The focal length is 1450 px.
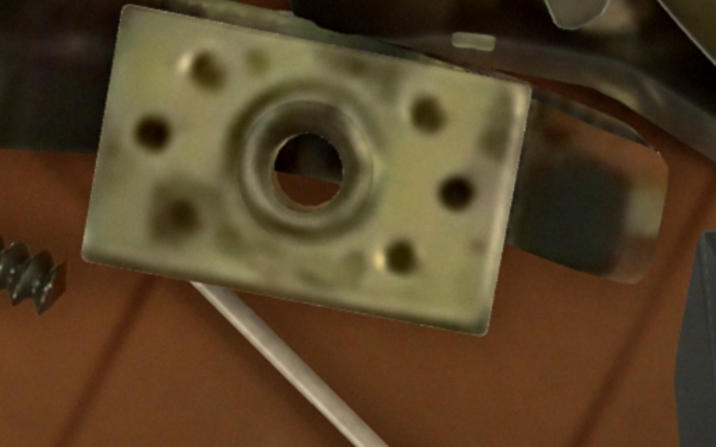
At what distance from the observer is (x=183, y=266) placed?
162 mm

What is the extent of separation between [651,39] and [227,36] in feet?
0.15

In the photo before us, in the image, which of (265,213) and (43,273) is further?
(43,273)

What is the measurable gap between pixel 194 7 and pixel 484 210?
4.2 cm

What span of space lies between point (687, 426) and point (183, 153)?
3.14 inches

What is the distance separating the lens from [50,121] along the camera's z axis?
17.1 centimetres

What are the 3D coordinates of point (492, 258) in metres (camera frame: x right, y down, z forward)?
(0.015, 0.004, 0.161)

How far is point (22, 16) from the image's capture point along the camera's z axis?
0.560 ft

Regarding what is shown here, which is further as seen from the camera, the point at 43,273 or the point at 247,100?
the point at 43,273

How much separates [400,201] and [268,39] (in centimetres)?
2.3

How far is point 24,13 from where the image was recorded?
0.17 meters

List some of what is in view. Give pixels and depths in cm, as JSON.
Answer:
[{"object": "metal bracket", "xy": [197, 134], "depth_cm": 16.1}]

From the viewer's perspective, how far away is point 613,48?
0.17m

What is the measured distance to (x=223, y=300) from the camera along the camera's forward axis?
0.612 ft

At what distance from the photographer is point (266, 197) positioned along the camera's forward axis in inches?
6.29

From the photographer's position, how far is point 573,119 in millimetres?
166

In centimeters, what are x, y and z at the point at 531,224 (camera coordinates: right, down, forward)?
(2.0, 0.0, 16.5)
